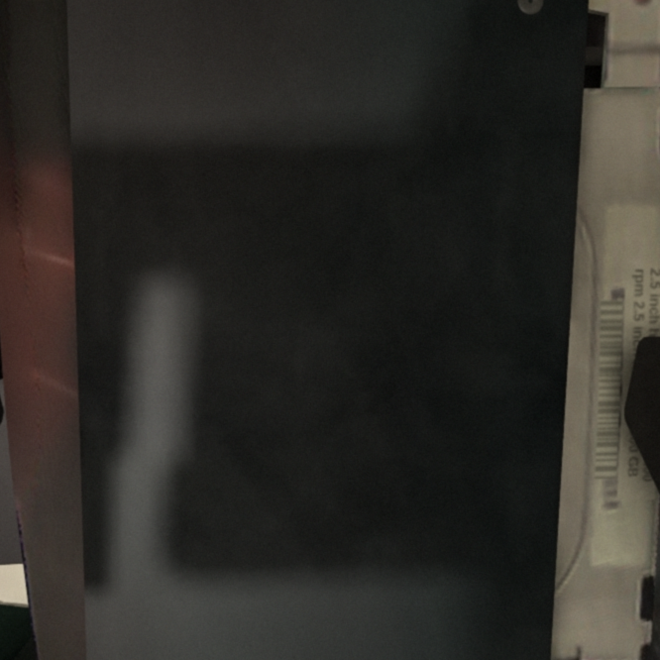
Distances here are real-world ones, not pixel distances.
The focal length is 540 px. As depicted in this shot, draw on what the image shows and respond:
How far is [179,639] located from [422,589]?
4.1 centimetres

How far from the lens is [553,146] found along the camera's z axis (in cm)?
8.2

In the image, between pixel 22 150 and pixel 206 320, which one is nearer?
pixel 206 320

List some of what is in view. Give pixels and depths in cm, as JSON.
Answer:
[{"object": "black cover", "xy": [282, 524], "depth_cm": 8.9}]

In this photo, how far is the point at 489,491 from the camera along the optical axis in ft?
0.291

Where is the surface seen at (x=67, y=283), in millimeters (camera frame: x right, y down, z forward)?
(-53, -9, 111)

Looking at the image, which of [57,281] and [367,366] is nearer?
[367,366]

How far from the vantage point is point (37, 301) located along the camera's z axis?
0.369 ft

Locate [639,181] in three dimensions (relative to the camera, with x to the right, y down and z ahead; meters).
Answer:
(0.050, -0.024, 0.084)

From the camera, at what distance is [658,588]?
0.304ft

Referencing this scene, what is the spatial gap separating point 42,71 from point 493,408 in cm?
10.7

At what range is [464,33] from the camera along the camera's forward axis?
0.080 metres

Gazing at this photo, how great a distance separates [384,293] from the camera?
0.085 m

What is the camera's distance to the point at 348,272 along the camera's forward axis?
3.32 inches

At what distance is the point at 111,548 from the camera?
8.9 centimetres

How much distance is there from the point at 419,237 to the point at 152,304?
1.70 inches

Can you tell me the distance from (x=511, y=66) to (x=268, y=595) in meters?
0.094
